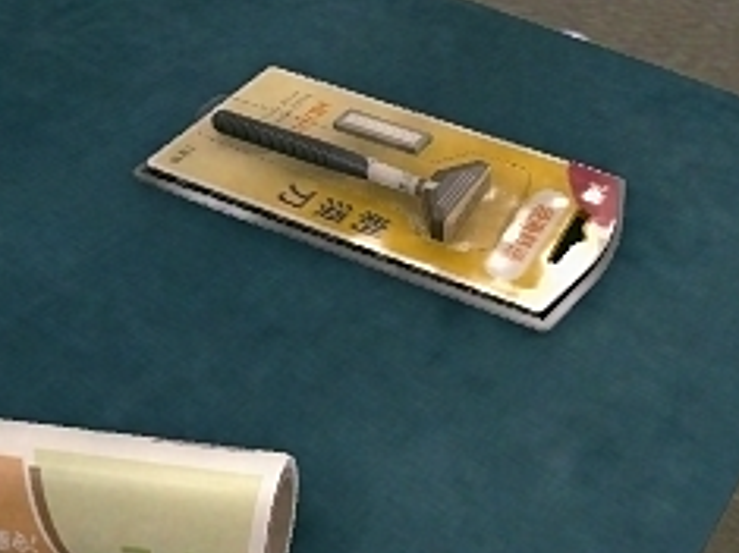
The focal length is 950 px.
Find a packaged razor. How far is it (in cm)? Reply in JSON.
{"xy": [479, 230], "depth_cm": 35.5}
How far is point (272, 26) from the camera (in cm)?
50.2
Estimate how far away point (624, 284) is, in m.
0.36
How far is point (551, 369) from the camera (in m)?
0.33
